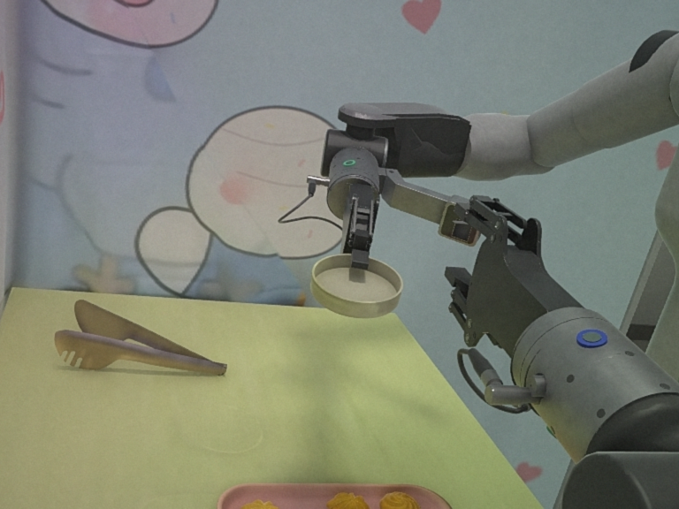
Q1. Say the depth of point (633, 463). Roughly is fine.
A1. The z-distance from the camera to point (633, 463) is 25 cm.

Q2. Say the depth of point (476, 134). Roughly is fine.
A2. Relative to the camera, point (476, 134) sits at a depth of 92 cm.

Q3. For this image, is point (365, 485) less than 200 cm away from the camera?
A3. yes

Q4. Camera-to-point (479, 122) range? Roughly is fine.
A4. As far as I can tell, point (479, 122) is 94 cm from the camera.

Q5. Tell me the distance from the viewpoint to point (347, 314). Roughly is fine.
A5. The distance between the camera and point (347, 314) comes out to 57 cm.

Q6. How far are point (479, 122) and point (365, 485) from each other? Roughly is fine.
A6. The vector from point (479, 122) to point (365, 485) has a length of 50 cm.

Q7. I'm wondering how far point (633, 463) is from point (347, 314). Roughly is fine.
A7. The distance from point (347, 314) to point (633, 463) is 34 cm.

